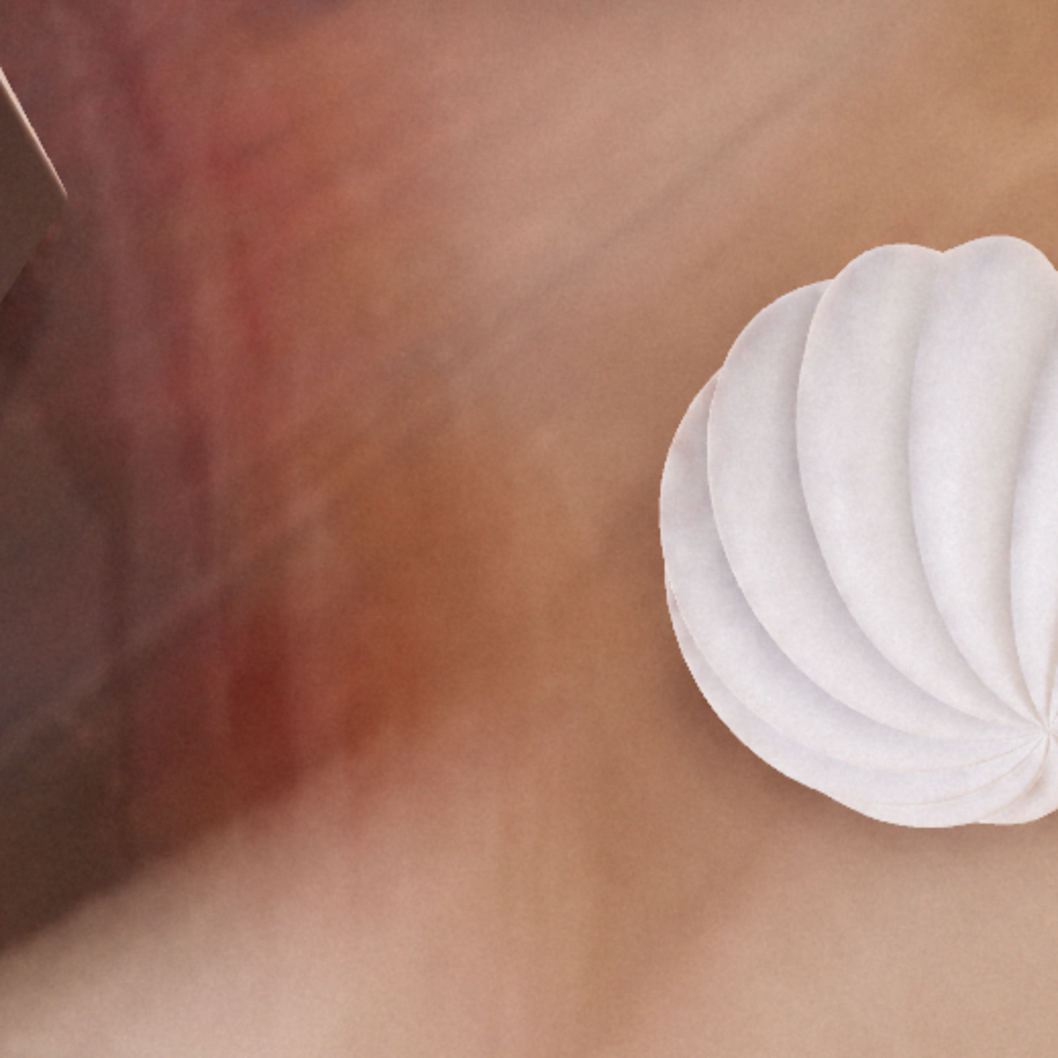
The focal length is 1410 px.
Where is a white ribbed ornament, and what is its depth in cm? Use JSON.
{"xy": [950, 504], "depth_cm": 12.0}
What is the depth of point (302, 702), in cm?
17.6
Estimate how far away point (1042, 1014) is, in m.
0.153
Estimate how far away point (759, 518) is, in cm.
12.8
